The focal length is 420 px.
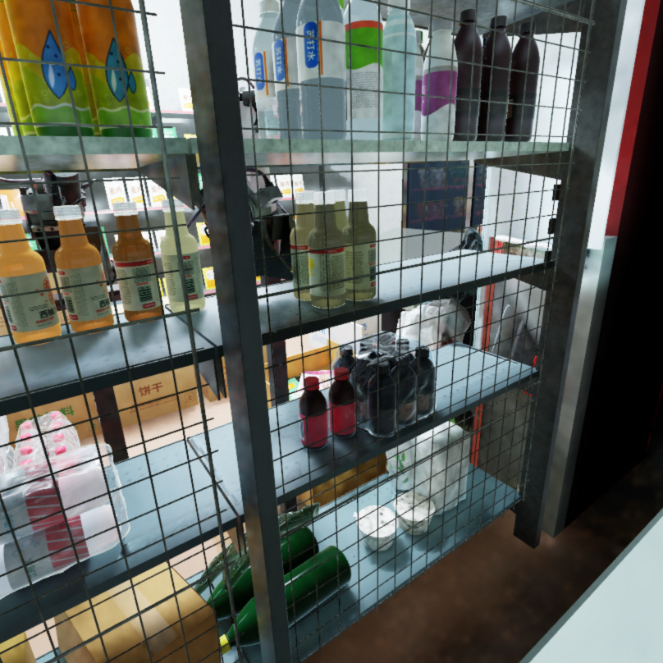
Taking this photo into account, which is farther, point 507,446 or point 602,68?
point 507,446

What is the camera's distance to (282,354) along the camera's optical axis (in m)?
1.21

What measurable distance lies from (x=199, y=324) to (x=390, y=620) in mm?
967

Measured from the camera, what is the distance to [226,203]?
0.47 meters

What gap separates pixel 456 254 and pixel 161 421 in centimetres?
164.5

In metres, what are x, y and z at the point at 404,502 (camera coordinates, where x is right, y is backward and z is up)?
(0.203, -1.219, -0.491)

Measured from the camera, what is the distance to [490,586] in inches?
48.00

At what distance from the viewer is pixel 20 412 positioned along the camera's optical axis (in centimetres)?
176.3

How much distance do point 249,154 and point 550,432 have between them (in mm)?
1089

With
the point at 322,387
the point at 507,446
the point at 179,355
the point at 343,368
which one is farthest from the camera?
the point at 322,387

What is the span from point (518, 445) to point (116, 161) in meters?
1.41

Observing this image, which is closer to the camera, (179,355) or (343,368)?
(179,355)

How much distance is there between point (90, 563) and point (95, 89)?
2.142 ft

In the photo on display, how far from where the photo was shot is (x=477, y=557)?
1.31 meters

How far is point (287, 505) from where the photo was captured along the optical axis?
54.11 inches

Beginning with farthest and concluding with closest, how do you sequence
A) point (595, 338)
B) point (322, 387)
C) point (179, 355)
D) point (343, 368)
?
point (322, 387) → point (595, 338) → point (343, 368) → point (179, 355)

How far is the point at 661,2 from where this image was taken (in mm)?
923

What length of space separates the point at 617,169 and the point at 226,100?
3.377ft

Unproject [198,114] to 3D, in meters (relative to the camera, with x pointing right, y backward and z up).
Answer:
(-0.154, -0.469, 0.249)

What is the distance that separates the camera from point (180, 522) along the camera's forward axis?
0.69 metres

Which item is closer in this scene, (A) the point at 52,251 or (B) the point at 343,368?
(A) the point at 52,251

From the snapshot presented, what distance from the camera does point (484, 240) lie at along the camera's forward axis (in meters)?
1.39

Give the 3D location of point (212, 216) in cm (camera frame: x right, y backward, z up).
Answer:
(-14.9, -50.5, 14.2)
